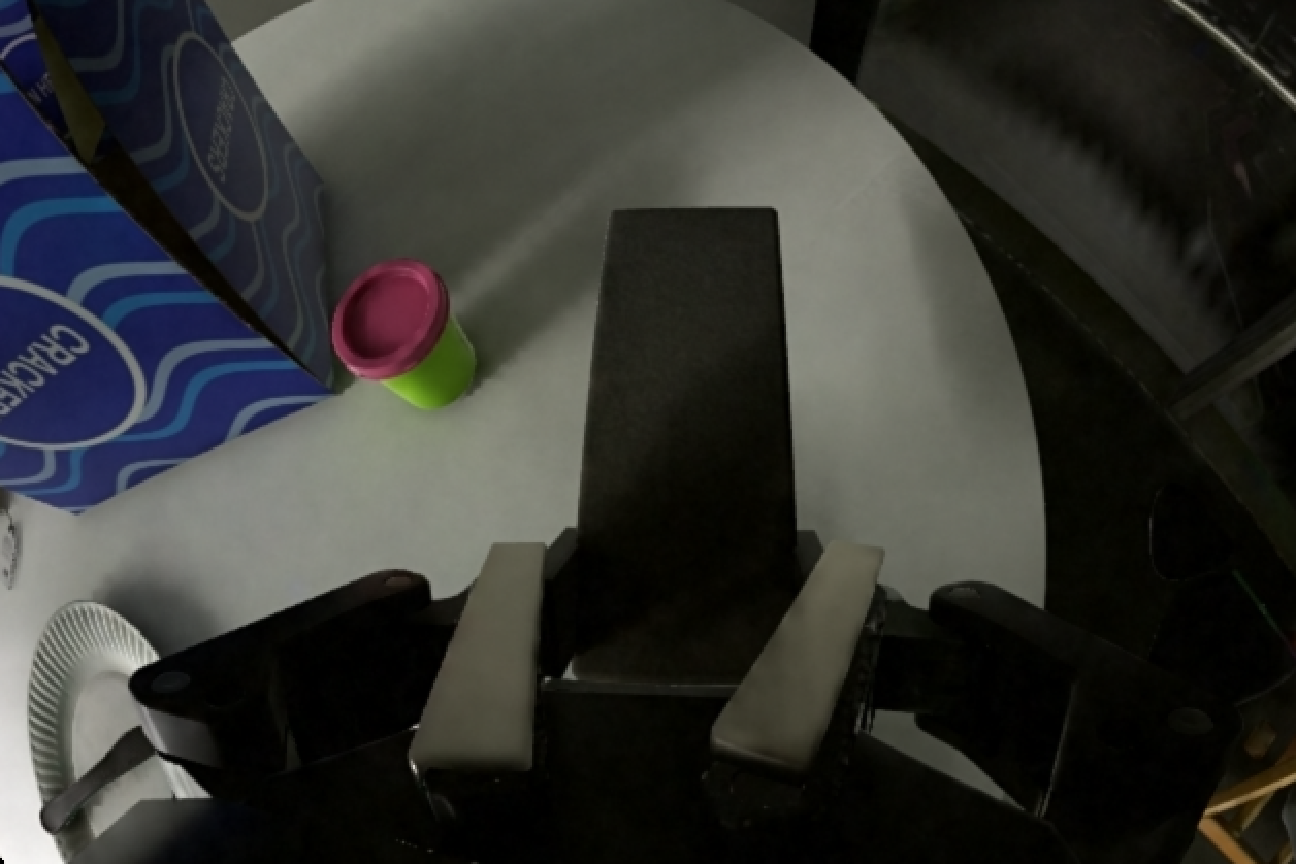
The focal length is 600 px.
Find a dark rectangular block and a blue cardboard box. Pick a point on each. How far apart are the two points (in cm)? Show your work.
Dark rectangular block: pixel (673, 390), depth ~ 14.2 cm
Blue cardboard box: pixel (201, 291), depth ~ 15.5 cm
Difference in the image plane ~ 18.3 cm
Depth difference = 15.5 - 14.2 = 1.3 cm
Distance = sqrt(difference in the image plane**2 + depth difference**2) = sqrt(18.3**2 + 1.3**2) = 18.3 cm
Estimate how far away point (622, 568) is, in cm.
12.4
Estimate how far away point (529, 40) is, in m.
0.353
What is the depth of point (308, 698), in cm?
7.0
